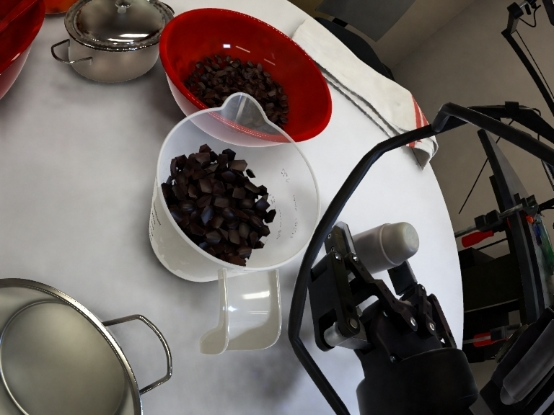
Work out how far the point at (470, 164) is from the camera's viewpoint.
157.4 cm

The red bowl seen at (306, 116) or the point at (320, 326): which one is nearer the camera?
The point at (320, 326)

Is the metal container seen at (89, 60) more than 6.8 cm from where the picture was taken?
Yep

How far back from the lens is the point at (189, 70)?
22.9 cm

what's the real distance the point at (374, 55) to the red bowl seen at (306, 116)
139.3 cm

